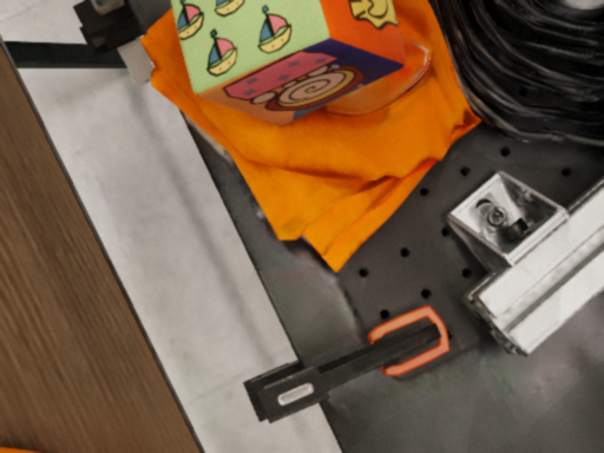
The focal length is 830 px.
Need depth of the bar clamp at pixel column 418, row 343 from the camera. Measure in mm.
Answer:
From where the picture was taken, the bar clamp at pixel column 418, row 343 is about 429 millimeters away.
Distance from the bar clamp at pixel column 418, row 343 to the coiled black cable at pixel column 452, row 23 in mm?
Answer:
The coiled black cable at pixel column 452, row 23 and the bar clamp at pixel column 418, row 343 sit about 170 millimeters from each other.
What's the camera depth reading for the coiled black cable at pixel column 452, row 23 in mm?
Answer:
The coiled black cable at pixel column 452, row 23 lies at roughly 439 millimeters from the camera.
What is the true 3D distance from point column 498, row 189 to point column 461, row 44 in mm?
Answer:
Point column 461, row 44 lies at a distance from point column 498, row 189 of about 81 millimeters.
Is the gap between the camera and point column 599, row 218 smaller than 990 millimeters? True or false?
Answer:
True.
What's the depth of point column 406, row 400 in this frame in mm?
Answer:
The camera is separated from point column 406, row 400 by 456 millimeters.
